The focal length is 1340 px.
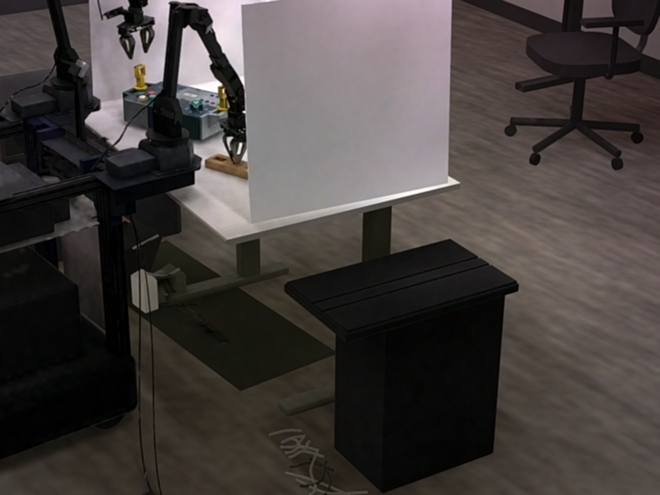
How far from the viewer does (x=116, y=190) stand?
3651 millimetres

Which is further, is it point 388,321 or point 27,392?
point 27,392

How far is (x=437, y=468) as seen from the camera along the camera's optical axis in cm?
390.5

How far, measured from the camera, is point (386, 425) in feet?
12.224

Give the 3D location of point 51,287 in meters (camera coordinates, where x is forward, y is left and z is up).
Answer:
(3.899, 0.807, -0.117)

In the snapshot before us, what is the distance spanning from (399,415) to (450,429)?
0.211 meters

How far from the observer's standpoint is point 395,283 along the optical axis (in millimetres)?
3721

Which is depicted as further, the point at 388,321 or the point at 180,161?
the point at 180,161

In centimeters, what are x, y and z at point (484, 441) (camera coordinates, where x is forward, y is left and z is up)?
(396.7, -45.6, -57.1)

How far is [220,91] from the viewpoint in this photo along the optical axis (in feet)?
13.884

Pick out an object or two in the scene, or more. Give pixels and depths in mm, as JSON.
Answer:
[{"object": "block", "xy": [228, 167], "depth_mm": 4009}]

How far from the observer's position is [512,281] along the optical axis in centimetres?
373.9

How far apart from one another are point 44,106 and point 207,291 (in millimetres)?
1044

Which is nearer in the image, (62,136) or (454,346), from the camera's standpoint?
(454,346)

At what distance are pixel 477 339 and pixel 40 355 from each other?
1270 millimetres

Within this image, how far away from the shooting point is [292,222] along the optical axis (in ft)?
12.198

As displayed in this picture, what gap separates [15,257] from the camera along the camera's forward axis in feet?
13.374

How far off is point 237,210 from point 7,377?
831 mm
